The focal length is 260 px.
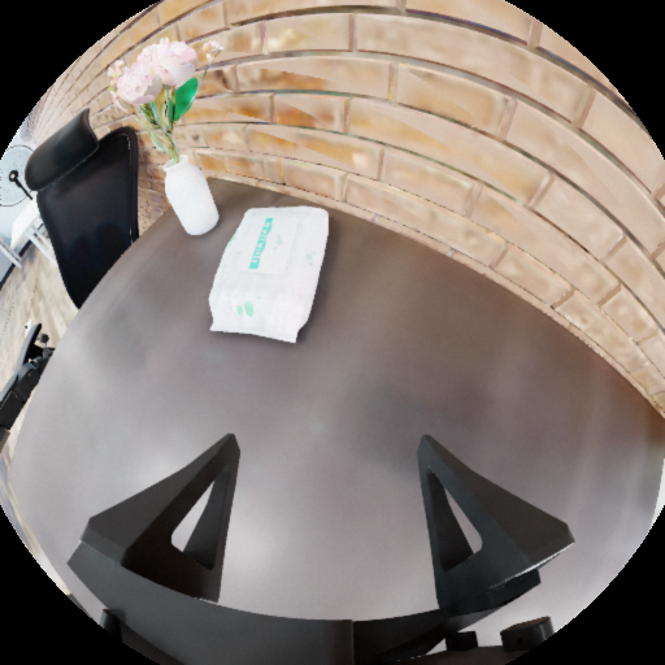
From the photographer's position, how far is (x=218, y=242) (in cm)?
35.2

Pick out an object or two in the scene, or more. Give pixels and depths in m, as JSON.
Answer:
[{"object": "white vase", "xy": [188, 183], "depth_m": 0.277}, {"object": "black office chair", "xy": [105, 169], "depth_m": 0.448}]

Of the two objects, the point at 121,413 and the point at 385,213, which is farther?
the point at 385,213

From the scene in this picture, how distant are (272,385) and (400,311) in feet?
0.557

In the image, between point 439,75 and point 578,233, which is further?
point 578,233

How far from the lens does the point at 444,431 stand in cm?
23.9

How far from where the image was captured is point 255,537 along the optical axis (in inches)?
7.55

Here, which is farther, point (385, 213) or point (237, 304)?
point (385, 213)

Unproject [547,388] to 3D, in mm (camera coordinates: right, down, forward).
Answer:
(285, 75, 253)

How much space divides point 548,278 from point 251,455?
0.434m

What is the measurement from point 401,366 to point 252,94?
1.463 ft

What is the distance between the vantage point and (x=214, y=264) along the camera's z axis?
333 millimetres

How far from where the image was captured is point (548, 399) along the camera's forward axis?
247mm

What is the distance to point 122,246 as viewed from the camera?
0.570 m

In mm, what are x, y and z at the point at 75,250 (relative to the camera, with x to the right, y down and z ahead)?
(-881, -283, 538)

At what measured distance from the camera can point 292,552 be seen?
186 mm

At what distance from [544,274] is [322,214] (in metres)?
0.321

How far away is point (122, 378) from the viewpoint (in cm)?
25.8
